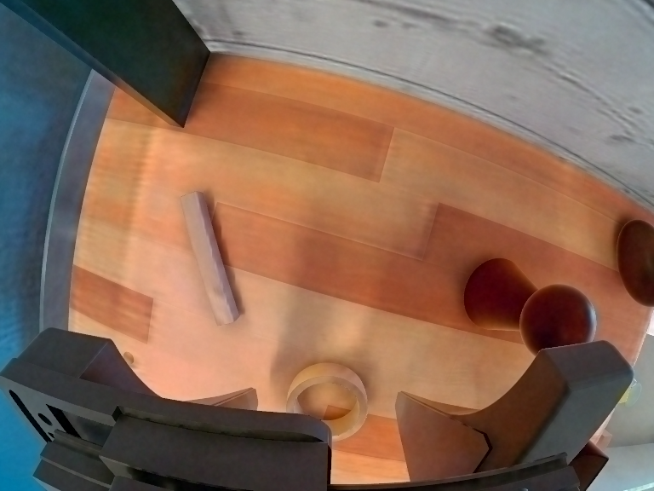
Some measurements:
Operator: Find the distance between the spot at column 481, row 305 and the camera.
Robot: ~14.8cm
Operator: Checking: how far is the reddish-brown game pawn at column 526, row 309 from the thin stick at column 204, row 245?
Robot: ~14.2cm
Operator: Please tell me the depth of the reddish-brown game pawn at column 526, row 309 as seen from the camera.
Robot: ~11.0cm
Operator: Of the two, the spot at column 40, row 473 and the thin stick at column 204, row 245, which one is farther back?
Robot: the thin stick at column 204, row 245
